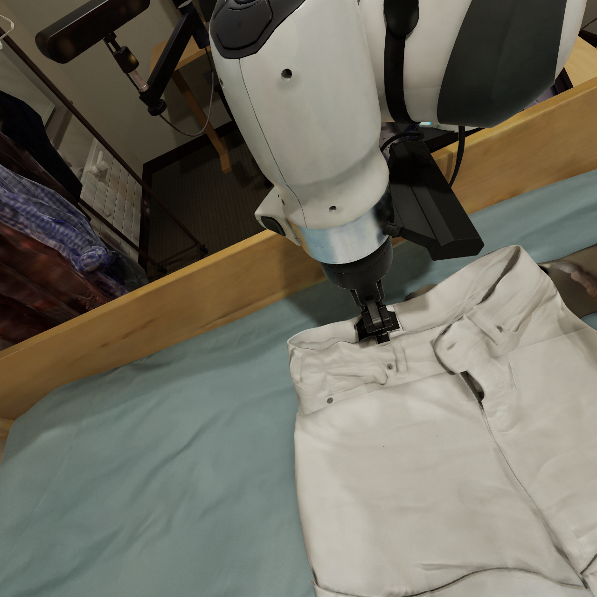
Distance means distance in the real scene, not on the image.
the spot at [11, 333] → the spot at [71, 173] length	854 mm
3D dist the spot at [16, 162] to the spot at [385, 373]	1280 mm
the spot at [43, 431] / the spot at [164, 268] distance	1597 mm
